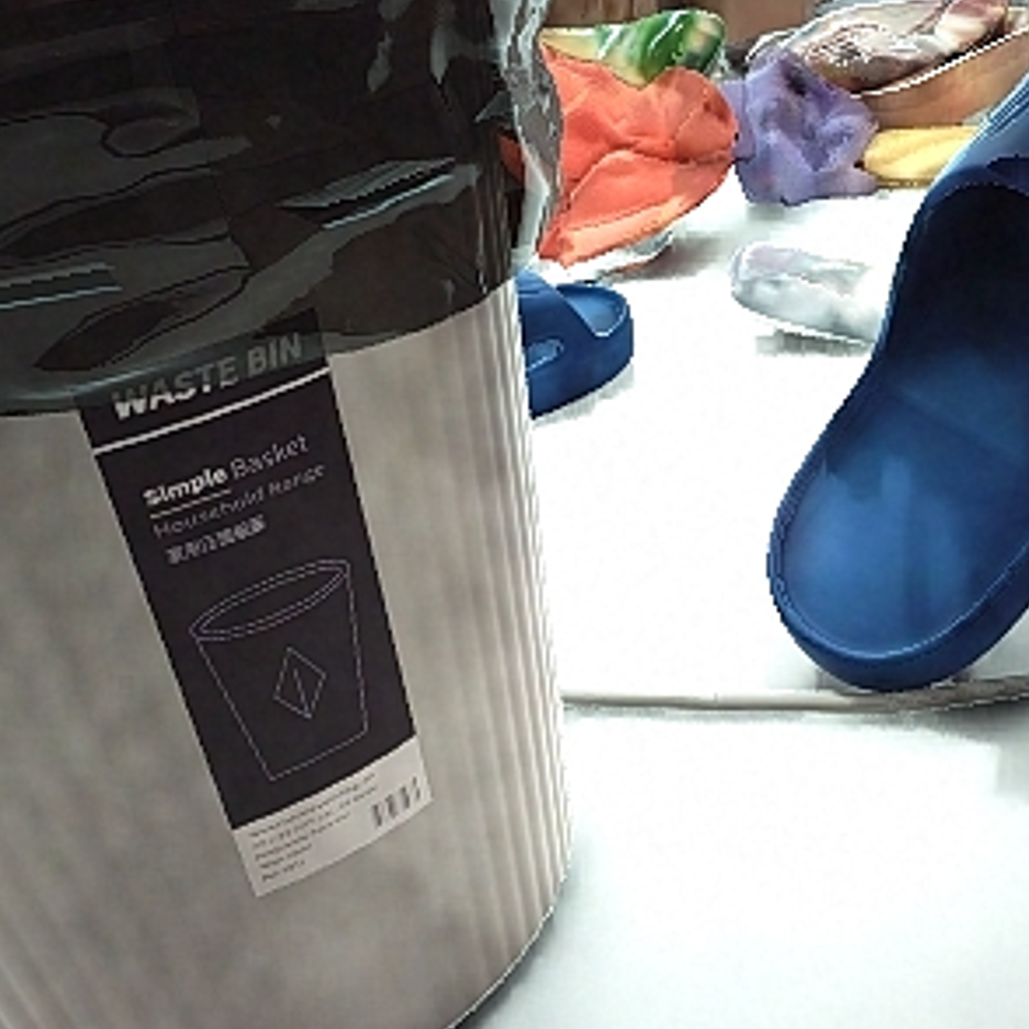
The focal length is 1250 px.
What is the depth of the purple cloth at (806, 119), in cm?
92.6
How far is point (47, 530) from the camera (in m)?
0.206
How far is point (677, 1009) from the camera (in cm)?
32.0
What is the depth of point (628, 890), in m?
0.358
